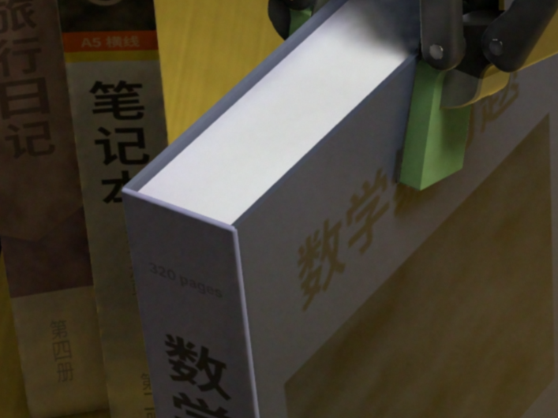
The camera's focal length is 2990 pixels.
The camera's distance to the point at column 490, row 416 comes out to 96.3 cm.
The distance from the camera to the point at column 22, row 141 is 103.7 cm.
Of the two, the point at column 341, row 335 and the point at column 210, row 40, the one nearest the camera is the point at column 341, row 335.
